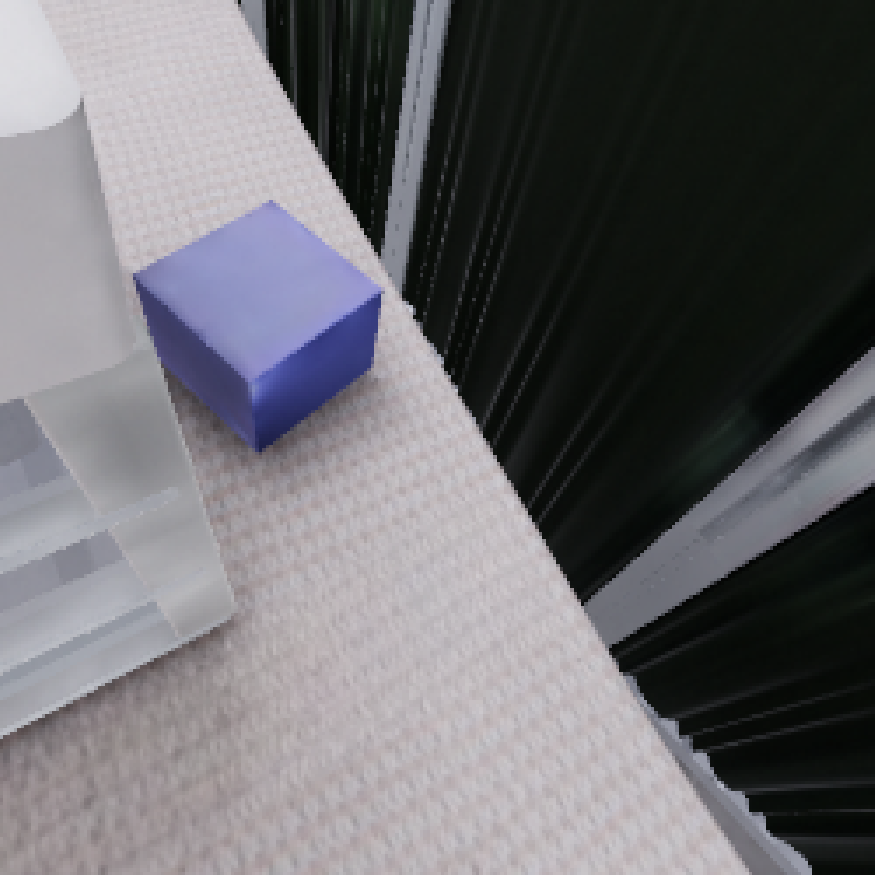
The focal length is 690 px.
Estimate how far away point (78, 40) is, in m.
0.452
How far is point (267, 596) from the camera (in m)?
0.284
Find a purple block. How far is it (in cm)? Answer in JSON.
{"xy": [292, 323], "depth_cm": 28.3}
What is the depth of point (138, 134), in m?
0.415
